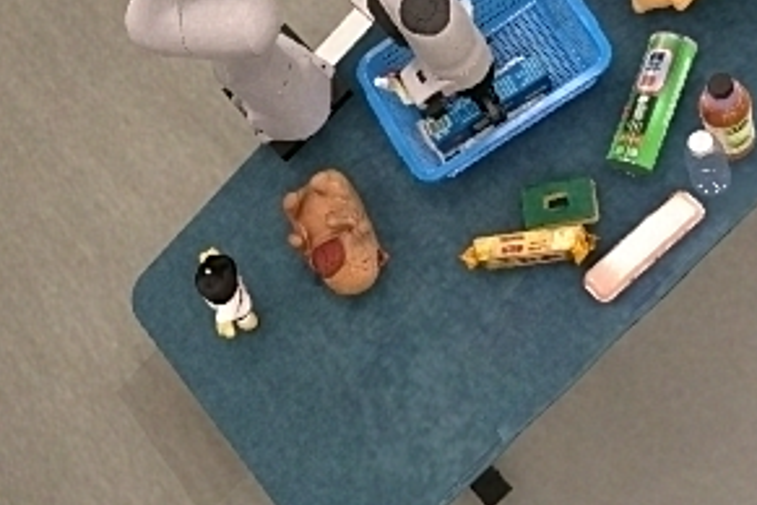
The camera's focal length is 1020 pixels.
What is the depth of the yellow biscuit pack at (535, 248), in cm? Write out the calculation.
Physical size ≈ 19.9 cm
Endpoints: (463, 257), (595, 241)
Apparent size = sqrt((595 - 463)^2 + (257 - 241)^2) = 133 px
Distance = focal length * physical size / apparent size = 1020 * 19.9 / 133 = 152.6 cm
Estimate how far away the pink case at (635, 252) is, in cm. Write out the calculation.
Physical size ≈ 19.9 cm
Endpoints: (590, 294), (694, 199)
Apparent size = sqrt((694 - 590)^2 + (294 - 199)^2) = 141 px
Distance = focal length * physical size / apparent size = 1020 * 19.9 / 141 = 144.0 cm
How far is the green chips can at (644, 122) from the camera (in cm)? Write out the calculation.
Physical size ≈ 21.1 cm
Endpoints: (625, 174), (676, 36)
Apparent size = sqrt((676 - 625)^2 + (174 - 36)^2) = 147 px
Distance = focal length * physical size / apparent size = 1020 * 21.1 / 147 = 146.4 cm
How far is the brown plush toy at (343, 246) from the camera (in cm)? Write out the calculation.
Physical size ≈ 20.4 cm
Endpoints: (301, 188), (371, 284)
Apparent size = sqrt((371 - 301)^2 + (284 - 188)^2) = 119 px
Distance = focal length * physical size / apparent size = 1020 * 20.4 / 119 = 174.9 cm
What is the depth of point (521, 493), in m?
2.279
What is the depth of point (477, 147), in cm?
157.9
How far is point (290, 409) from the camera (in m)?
1.750
